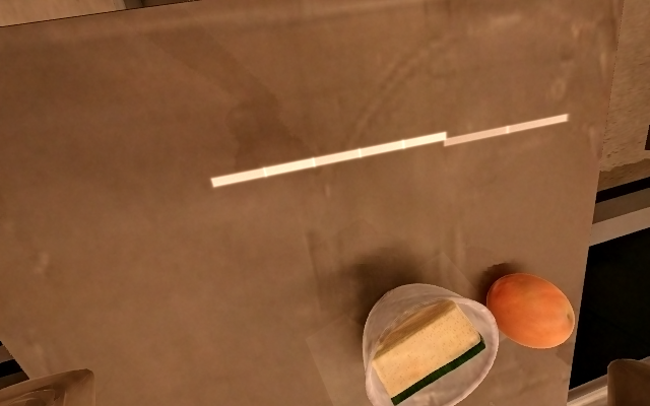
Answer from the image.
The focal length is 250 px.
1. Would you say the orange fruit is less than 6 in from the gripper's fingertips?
No.
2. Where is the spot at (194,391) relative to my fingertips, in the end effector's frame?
5.5 in left; 5.0 in down; 8.0 in forward.
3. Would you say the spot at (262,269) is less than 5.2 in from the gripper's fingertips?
No.
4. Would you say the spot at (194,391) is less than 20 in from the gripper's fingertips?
Yes.
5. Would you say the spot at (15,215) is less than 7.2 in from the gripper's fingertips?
No.
